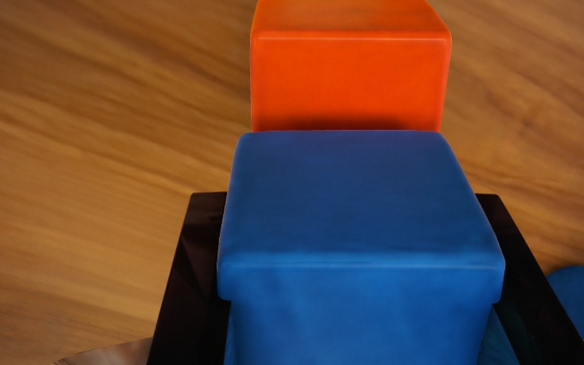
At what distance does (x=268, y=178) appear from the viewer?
0.072 metres

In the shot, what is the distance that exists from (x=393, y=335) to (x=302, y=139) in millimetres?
30

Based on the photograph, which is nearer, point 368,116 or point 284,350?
point 284,350

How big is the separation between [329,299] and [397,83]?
0.130 ft

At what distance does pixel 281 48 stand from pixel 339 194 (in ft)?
0.089

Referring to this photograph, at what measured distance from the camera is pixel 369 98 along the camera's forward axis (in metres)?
0.088

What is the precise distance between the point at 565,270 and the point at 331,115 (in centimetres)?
18.0

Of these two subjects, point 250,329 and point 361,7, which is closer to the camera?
point 250,329

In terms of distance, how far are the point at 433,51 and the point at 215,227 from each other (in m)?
0.040

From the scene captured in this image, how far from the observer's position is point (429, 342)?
64 millimetres

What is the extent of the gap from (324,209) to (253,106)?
0.095 ft

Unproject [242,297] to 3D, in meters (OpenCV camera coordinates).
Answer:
(-0.005, 0.012, 0.060)

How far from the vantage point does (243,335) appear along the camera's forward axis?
0.207 ft

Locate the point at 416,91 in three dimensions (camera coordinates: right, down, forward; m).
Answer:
(0.018, -0.014, 0.088)

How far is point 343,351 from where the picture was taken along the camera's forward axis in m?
0.064

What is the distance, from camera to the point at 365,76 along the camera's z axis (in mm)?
87

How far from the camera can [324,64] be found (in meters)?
0.086

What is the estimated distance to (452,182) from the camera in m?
0.071

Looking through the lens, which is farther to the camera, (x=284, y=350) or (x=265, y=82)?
(x=265, y=82)

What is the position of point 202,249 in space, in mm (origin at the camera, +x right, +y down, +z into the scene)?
(-10, 8, 68)

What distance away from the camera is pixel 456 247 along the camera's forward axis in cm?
6.0
